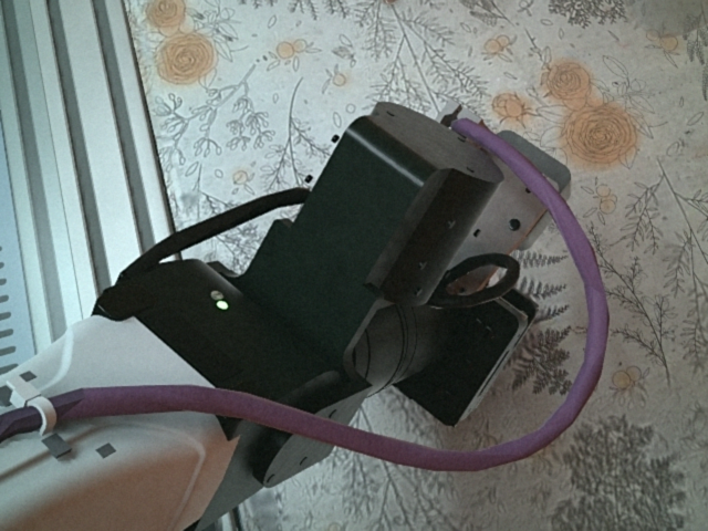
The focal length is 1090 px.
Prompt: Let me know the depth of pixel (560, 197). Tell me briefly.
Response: Roughly 42.2cm from the viewpoint.

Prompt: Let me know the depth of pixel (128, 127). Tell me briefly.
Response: Roughly 68.5cm from the viewpoint.

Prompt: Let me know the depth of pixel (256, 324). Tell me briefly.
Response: Roughly 37.0cm from the viewpoint.

